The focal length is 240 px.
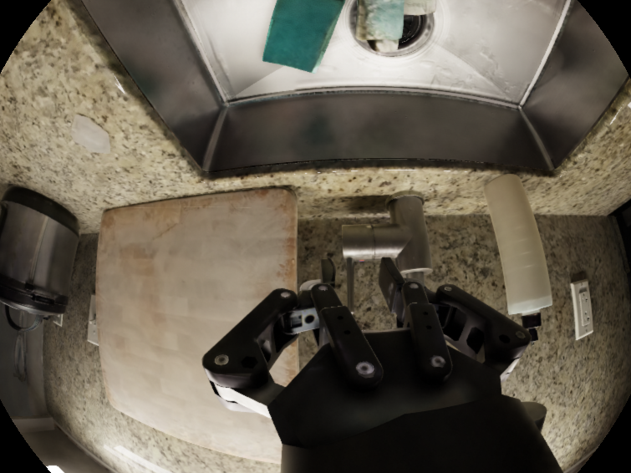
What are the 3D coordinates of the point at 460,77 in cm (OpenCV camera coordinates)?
(22.3, -24.3, 27.0)

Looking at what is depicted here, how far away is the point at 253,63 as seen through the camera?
0.905 ft

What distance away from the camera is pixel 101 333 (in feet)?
0.952

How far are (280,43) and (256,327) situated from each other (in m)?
0.312

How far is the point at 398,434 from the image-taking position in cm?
3.1

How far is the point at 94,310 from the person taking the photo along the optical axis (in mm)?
365

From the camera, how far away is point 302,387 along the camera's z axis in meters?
0.066

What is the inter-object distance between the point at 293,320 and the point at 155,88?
0.253 m

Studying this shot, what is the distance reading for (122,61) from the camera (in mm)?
125

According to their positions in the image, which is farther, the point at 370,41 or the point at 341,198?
the point at 341,198

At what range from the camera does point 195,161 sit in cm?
27.3

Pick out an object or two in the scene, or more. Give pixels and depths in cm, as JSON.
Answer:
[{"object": "white soap bottle", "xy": [521, 298], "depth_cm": 19.9}]

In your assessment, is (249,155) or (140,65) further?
(249,155)

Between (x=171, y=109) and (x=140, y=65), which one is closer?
(x=140, y=65)

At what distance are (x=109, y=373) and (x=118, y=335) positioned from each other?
92 mm

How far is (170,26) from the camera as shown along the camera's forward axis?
17.0 centimetres

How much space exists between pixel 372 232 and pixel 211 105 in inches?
11.29

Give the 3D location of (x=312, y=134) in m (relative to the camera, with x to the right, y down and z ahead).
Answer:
(-0.004, -0.131, 0.294)
